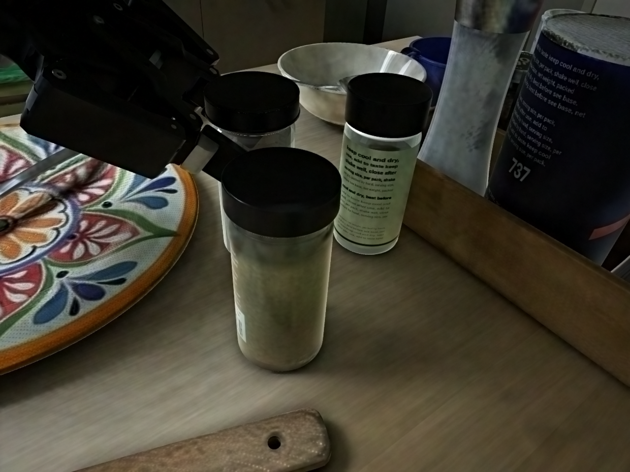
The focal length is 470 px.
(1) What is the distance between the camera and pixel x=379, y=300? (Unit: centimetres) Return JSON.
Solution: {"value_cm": 29.2}
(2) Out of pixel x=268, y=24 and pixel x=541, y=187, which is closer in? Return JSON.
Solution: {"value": "pixel x=541, y=187"}
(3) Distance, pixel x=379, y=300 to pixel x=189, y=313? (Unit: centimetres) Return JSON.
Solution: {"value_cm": 11.4}
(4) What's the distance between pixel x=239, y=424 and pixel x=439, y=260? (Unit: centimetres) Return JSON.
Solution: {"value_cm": 17.3}
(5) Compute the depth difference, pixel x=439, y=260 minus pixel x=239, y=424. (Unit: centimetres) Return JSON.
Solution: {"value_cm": 10.0}
